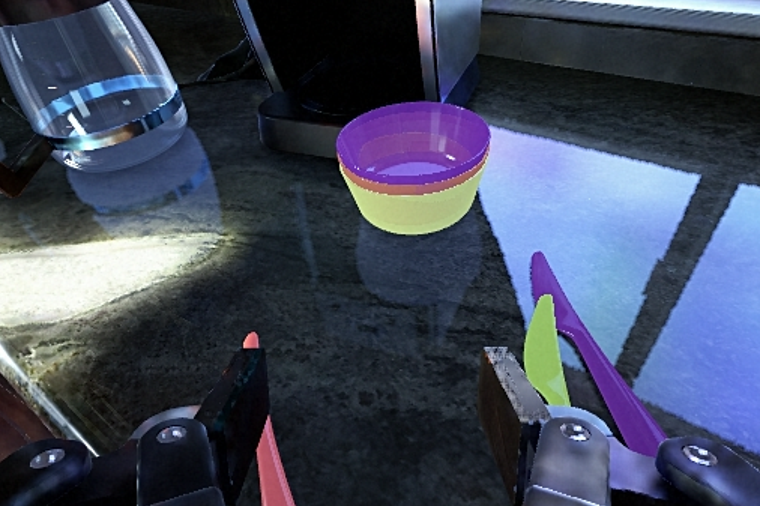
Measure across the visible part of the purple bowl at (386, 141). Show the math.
True size ≈ 12.0 cm
Opposite edges: (336, 143), (489, 143)
Apparent size = 489 - 336 = 153 px
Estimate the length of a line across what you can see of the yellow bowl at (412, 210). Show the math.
True size ≈ 9.4 cm
Opposite edges: (356, 200), (475, 192)
Apparent size = √((475 - 356)² + (200 - 192)²) = 119 px
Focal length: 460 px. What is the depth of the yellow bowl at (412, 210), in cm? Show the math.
Depth = focal length · true size / apparent size = 460 · 9.4 / 119 = 36.3 cm
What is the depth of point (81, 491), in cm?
8.0
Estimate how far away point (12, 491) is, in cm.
7.2
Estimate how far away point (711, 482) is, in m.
0.073
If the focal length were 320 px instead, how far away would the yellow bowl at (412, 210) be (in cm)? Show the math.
Depth = focal length · true size / apparent size = 320 · 9.4 / 119 = 25.3 cm
